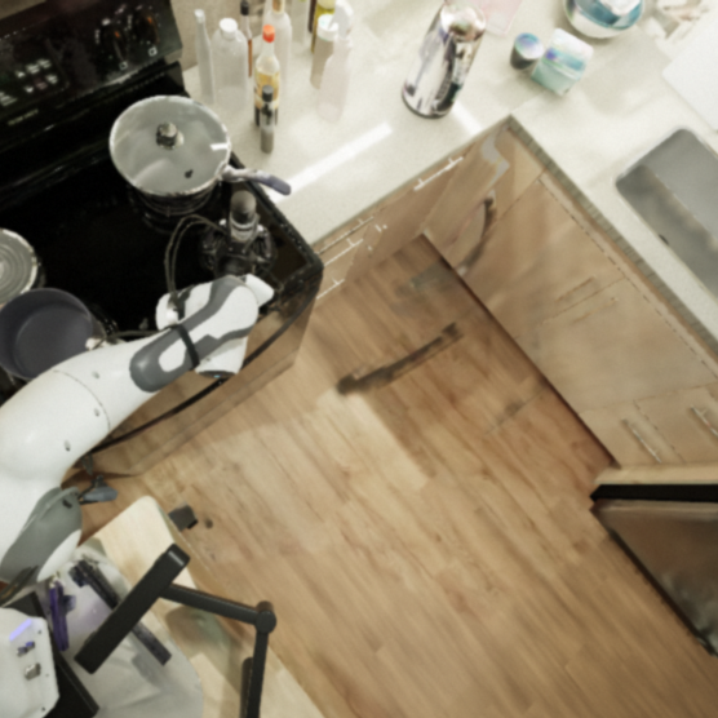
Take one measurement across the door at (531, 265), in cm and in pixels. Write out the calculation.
True span ≈ 40.1 cm
Edges: (495, 224), (569, 307)
Span in pixels = √((569 − 495)² + (307 − 224)²) = 111 px
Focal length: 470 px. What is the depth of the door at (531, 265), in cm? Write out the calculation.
Distance from the camera = focal length × true span / span in pixels = 470 × 40.1 / 111 = 169.8 cm
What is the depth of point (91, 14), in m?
0.884
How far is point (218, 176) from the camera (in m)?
1.051
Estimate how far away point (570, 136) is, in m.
1.390
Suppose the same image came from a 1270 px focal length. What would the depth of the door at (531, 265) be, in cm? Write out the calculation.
Distance from the camera = focal length × true span / span in pixels = 1270 × 40.1 / 111 = 458.8 cm
